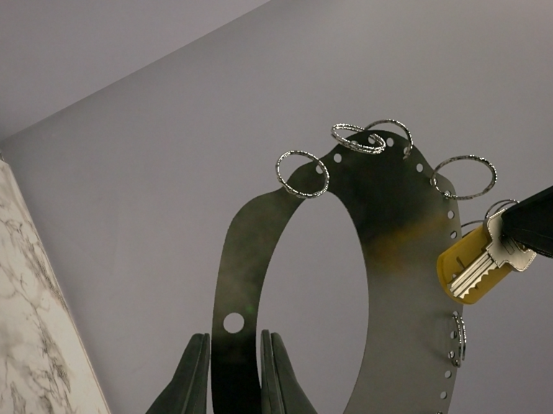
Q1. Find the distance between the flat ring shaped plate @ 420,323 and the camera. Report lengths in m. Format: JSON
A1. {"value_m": 0.156}

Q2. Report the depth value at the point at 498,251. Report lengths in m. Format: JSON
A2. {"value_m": 0.143}

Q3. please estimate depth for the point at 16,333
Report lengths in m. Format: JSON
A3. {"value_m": 0.370}

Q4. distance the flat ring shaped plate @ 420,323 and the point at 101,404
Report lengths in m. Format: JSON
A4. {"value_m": 0.517}

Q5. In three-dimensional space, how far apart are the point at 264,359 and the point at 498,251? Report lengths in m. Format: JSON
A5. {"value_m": 0.105}

